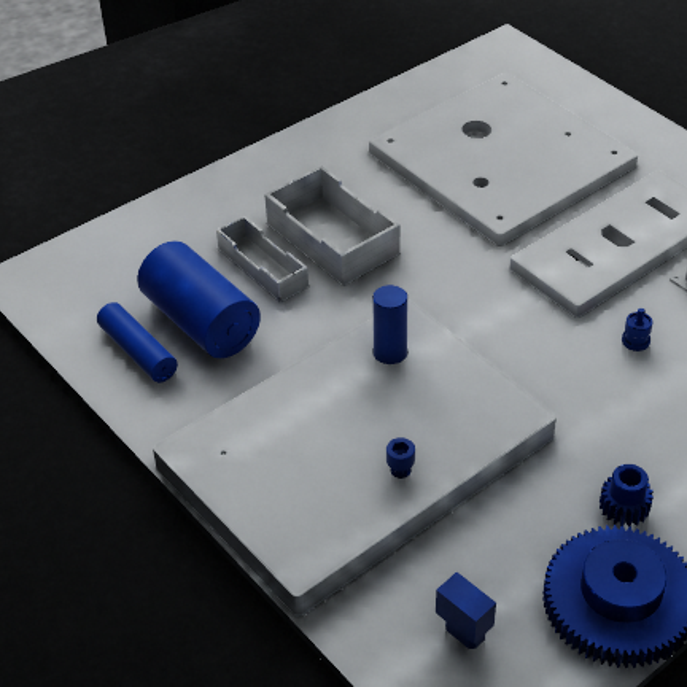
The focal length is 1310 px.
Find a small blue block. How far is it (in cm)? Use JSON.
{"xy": [468, 611], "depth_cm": 50.7}
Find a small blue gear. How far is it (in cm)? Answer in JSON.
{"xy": [635, 492], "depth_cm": 55.8}
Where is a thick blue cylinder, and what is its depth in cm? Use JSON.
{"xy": [213, 296], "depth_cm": 62.0}
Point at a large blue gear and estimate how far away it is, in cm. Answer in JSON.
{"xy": [613, 593], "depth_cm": 52.1}
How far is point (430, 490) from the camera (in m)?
0.56
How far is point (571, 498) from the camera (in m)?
0.58
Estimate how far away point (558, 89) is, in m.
0.81
